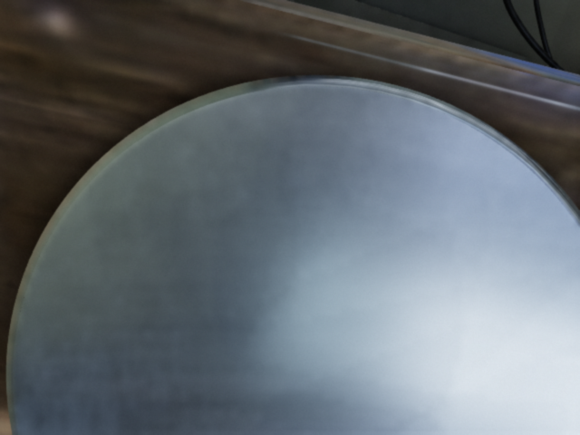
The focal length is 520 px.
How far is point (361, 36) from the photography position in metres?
0.075

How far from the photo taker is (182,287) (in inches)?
2.63

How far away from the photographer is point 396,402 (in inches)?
2.62

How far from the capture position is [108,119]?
82 millimetres

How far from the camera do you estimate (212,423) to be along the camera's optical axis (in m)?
0.068

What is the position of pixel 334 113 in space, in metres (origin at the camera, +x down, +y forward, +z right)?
(-0.013, 0.064, 0.005)

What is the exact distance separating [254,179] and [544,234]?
3.6 cm

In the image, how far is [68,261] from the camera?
67 millimetres

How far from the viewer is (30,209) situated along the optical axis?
8.9 cm

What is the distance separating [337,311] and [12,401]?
4.5cm

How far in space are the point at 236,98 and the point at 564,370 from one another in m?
0.053

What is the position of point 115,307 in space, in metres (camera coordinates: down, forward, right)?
(0.012, 0.067, -0.023)

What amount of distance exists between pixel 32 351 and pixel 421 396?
0.168 ft

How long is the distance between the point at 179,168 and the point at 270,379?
29 millimetres

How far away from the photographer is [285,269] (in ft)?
0.216

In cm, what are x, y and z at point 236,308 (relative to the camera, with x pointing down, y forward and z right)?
(1.2, 6.7, -0.7)

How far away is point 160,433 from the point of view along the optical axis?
0.069 m

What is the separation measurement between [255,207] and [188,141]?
12 millimetres
